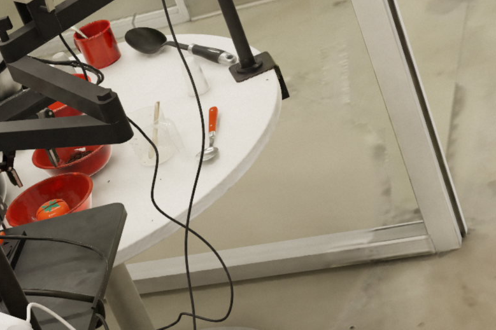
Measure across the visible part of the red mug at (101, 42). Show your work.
Physical size ≈ 8.3 cm
Endpoints: (79, 51), (115, 38)
Size in the image = √((115 − 79)² + (51 − 38)²) = 38 px
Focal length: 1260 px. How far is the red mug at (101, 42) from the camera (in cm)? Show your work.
Depth = focal length × physical size / size in the image = 1260 × 8.3 / 38 = 275.2 cm
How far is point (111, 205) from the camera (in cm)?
190.8
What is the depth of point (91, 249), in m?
1.776
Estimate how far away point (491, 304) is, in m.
2.747
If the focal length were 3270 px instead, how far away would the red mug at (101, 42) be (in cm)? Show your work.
Depth = focal length × physical size / size in the image = 3270 × 8.3 / 38 = 714.2 cm
